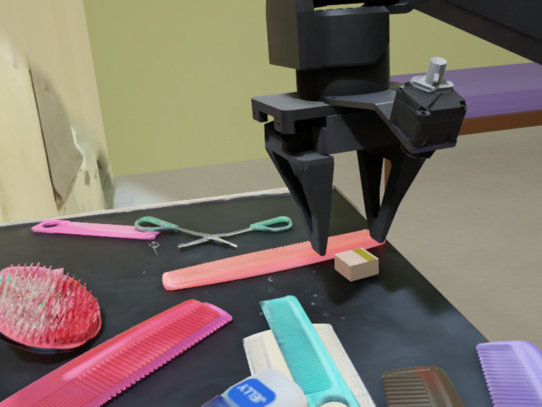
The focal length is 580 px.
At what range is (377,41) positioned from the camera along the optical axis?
12.32 inches

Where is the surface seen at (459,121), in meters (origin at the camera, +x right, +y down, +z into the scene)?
(0.087, -0.038, 0.264)

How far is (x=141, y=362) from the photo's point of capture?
1.184ft

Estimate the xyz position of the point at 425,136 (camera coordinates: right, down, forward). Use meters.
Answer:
(0.071, -0.031, 0.263)

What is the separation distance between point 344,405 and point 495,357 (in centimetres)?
10.3

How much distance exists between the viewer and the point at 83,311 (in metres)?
0.408

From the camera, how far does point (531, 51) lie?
1.548ft

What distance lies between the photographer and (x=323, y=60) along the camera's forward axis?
0.313 m

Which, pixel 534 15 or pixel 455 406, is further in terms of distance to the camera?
pixel 534 15

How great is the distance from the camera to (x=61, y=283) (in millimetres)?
422

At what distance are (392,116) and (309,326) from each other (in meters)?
0.172

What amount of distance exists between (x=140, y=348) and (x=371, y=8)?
0.822 feet

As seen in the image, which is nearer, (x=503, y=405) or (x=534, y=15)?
(x=503, y=405)

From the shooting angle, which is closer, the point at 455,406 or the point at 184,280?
the point at 455,406

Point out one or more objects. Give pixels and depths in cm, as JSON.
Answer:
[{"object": "red comb", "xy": [70, 386], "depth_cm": 34.2}, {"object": "large coral comb", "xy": [340, 244], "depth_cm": 52.5}, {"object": "teal comb", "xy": [293, 328], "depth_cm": 39.2}, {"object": "red hairbrush", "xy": [13, 292], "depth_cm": 40.4}, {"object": "small beige box", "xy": [364, 263], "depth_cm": 46.5}]

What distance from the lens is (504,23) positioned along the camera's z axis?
0.468m

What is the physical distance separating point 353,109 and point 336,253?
20.8 cm

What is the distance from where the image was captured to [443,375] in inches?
13.16
